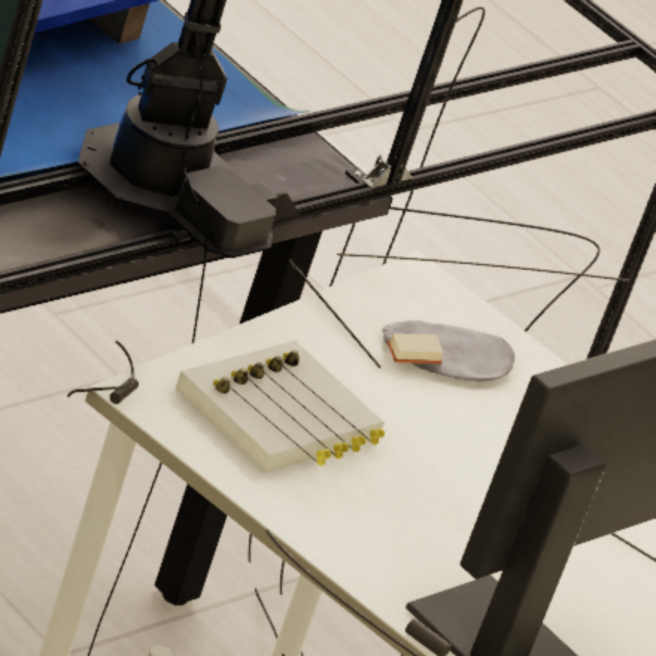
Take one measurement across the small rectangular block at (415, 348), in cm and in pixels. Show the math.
Real size ≈ 6.7 cm
Opposite edges: (389, 348), (442, 348)
Size in pixels = 442 - 389 = 53 px
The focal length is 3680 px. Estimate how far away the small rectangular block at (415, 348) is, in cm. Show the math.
Distance from the camera = focal length · real size / size in pixels = 3680 · 6.7 / 53 = 465.2 cm
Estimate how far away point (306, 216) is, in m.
4.84
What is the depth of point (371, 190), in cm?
489.9
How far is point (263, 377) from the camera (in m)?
4.49
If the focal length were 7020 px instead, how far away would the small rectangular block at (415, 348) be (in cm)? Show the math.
Distance from the camera = focal length · real size / size in pixels = 7020 · 6.7 / 53 = 887.4 cm
